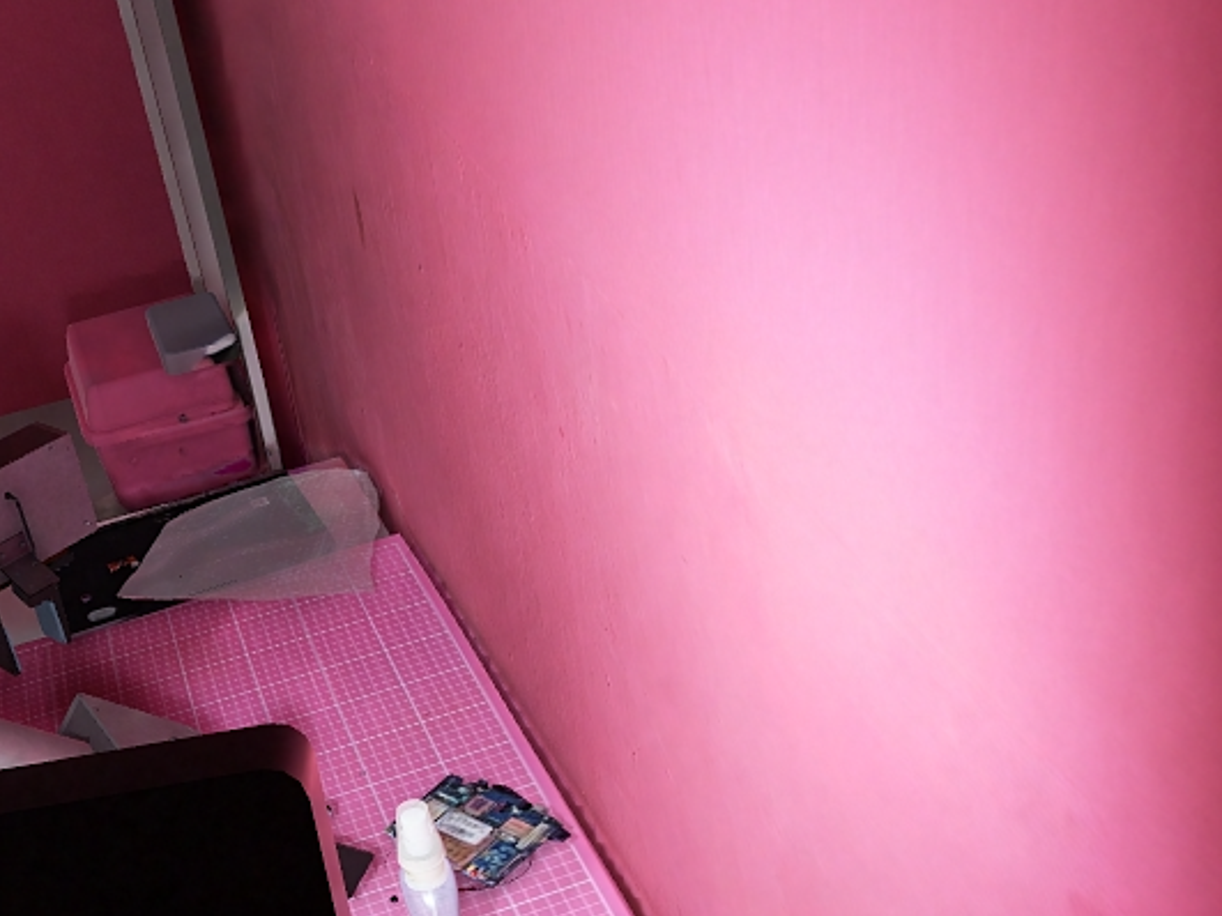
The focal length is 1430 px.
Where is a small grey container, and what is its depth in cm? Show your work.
Position in the image: (178, 327)
Edge pixels: (154, 343), (229, 323)
Size in the image = √((229 − 154)² + (343 − 323)²) = 78 px
Actual size ≈ 9.0 cm
Depth = focal length × actual size ÷ size in the image = 1430 × 9.0 ÷ 78 = 165.0 cm
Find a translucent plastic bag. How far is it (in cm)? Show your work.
Position in the image: (316, 535)
Edge pixels: (152, 545), (379, 528)
Size in the image = √((379 − 152)² + (545 − 528)²) = 228 px
Actual size ≈ 20.2 cm
Depth = focal length × actual size ÷ size in the image = 1430 × 20.2 ÷ 228 = 126.7 cm
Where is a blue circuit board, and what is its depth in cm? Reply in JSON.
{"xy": [459, 806], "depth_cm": 92.1}
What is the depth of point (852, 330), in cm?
42.8
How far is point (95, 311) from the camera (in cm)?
247.7
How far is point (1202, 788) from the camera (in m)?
0.335
